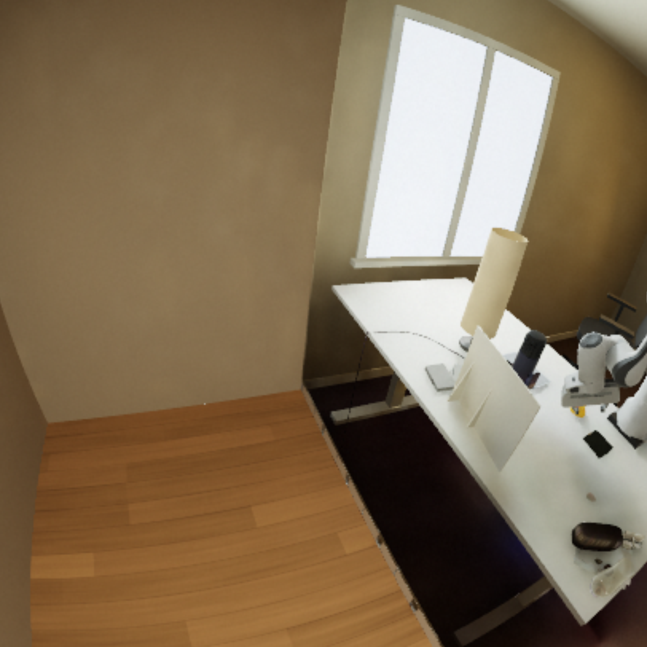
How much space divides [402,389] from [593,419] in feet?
3.571

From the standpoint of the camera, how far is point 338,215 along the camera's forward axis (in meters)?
1.742

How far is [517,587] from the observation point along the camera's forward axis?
126.8cm

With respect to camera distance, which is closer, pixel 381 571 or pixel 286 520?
pixel 381 571

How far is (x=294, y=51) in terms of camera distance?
4.149 feet

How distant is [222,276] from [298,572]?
130.2cm

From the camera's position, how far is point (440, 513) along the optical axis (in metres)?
1.609

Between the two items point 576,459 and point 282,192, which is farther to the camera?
point 282,192

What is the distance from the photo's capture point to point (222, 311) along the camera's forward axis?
5.908 ft

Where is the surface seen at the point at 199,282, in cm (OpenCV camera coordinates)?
(-55.2, -18.2, 168.1)

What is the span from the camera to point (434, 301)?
1.769 metres

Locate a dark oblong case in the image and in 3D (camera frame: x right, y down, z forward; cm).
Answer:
[611, 542], at (73.0, 55.7, 69.0)

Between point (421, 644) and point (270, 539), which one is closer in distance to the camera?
point (421, 644)

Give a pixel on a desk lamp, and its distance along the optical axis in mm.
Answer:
(483, 308), 1317 mm

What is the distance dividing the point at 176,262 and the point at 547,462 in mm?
1590

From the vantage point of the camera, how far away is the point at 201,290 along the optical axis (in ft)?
5.592

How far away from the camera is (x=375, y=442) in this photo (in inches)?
77.51

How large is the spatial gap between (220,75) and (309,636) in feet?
6.880

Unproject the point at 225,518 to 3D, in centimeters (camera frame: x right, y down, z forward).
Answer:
(-42.7, 83.4, 149.7)
